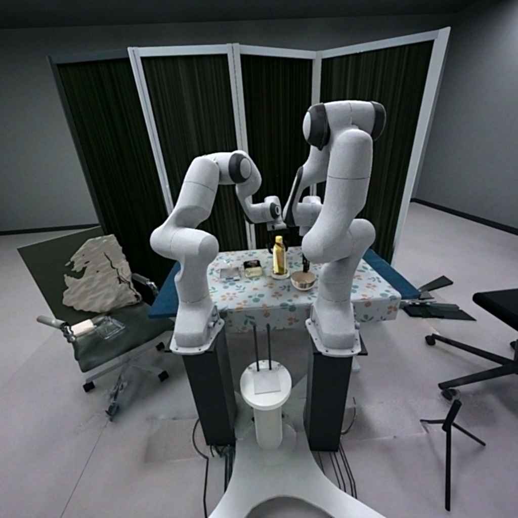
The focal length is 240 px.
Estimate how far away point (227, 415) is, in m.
1.07
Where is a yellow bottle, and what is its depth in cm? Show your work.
Location: (280, 265)
Opposite edges: (279, 242), (279, 275)
Size in the image = 275 − 242 = 33 px
Physical size ≈ 17.2 cm
Depth = focal length × physical size / size in the image = 240 × 17.2 / 33 = 125.1 cm
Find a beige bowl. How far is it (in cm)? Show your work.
Location: (300, 276)
Opposite edges: (291, 280), (315, 280)
Size in the image = 315 − 291 = 24 px
Physical size ≈ 10.7 cm
Depth = focal length × physical size / size in the image = 240 × 10.7 / 24 = 107.0 cm
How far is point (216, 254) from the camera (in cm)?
75.0
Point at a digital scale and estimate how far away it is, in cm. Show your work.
Location: (225, 272)
Opposite edges: (219, 276), (239, 273)
Size in the image = √((239 − 219)² + (276 − 273)²) = 20 px
Physical size ≈ 10.2 cm
Depth = focal length × physical size / size in the image = 240 × 10.2 / 20 = 122.4 cm
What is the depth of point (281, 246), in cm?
115.7
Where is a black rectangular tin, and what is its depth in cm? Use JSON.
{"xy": [252, 270], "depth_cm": 122.3}
